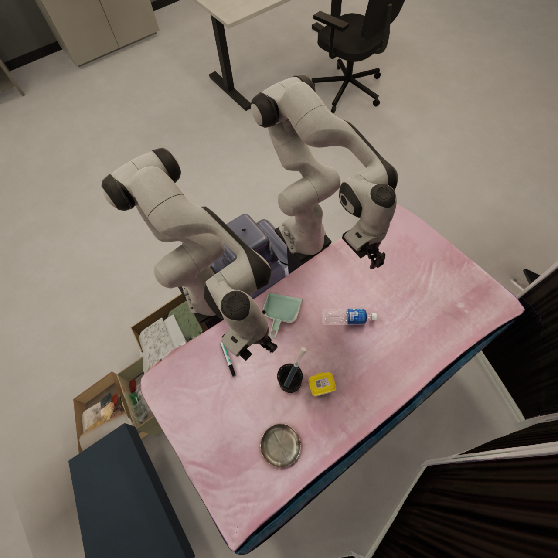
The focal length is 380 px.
**Question:** How far is the silver metal plate at (274, 447) from me, looking through this camera? [metres] Leave out the unit.
**Answer:** 1.3

**Question:** Is the green dustpan at (283, 309) more remote from the camera than the surface at (177, 329)?
**Answer:** No

**Question:** What's the distance to the clear plastic bottle at (352, 319) from the camera position? [metres] Leave out the unit.
**Answer:** 1.5

**Question:** Depth to the surface at (166, 180), please. [metres] Leave out the unit.
**Answer:** 0.9

**Question:** Which is nearest the camera out of the surface at (216, 514) and the surface at (464, 534)?
**Answer:** surface at (464, 534)

**Question:** For my depth test, please say which of the surface at (307, 329) and the surface at (127, 207) is the farther object.
**Answer:** surface at (307, 329)

**Question:** So how far away from us is the surface at (431, 337) in this picture? [metres] Leave out the unit.
**Answer:** 1.5

